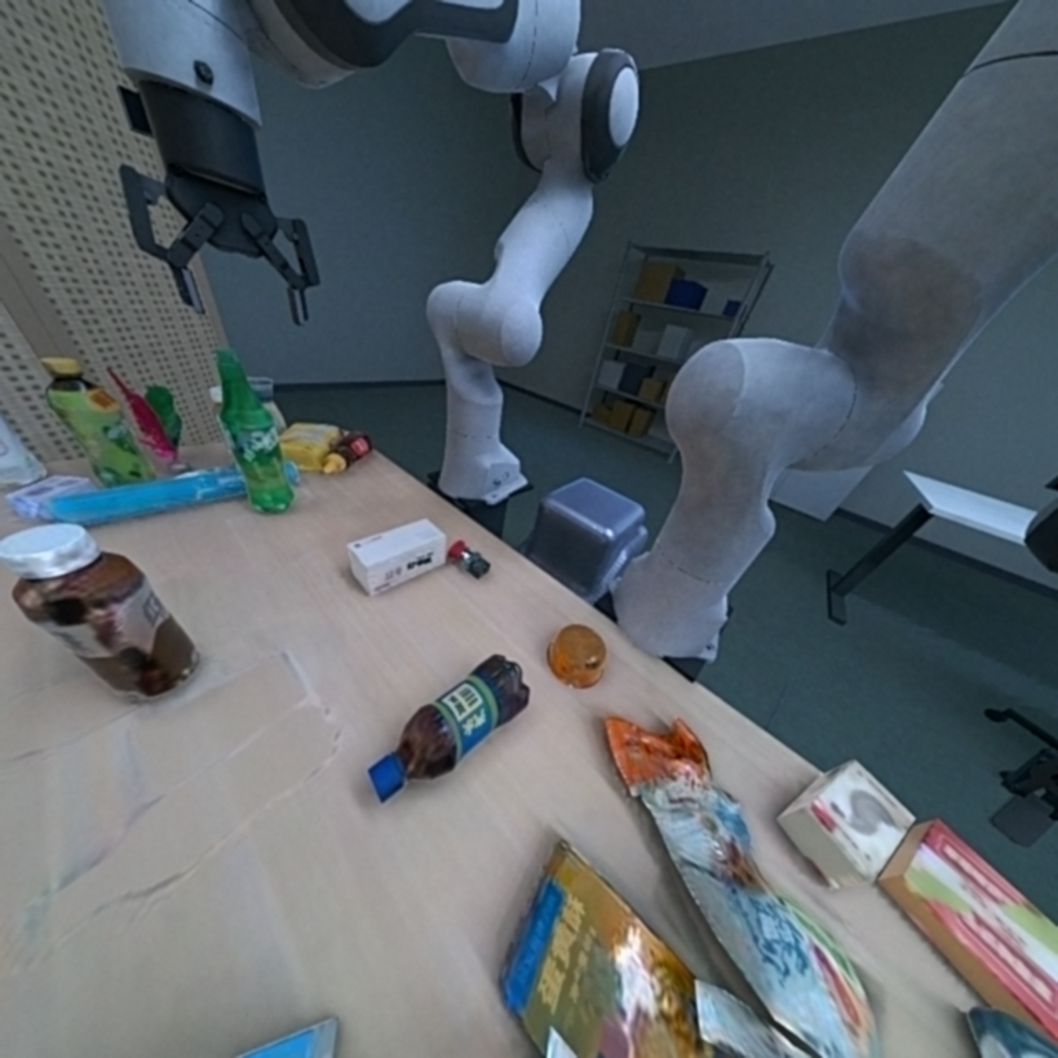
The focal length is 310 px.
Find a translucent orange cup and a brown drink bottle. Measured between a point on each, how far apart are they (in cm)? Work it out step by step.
Translucent orange cup: pixel (565, 660), depth ≈ 38.9 cm
Brown drink bottle: pixel (138, 623), depth ≈ 27.0 cm
Difference across the image ≈ 39.1 cm
Depth difference = 38.9 − 27.0 = 11.9 cm
Straight-line distance = √(difference across the image² + depth difference²) = √(39.1² + 11.9²) = 40.9 cm
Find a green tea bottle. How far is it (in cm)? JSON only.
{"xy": [109, 445], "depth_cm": 49.5}
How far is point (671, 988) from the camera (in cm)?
21.8
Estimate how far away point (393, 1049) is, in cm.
19.1
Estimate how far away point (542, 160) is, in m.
0.528
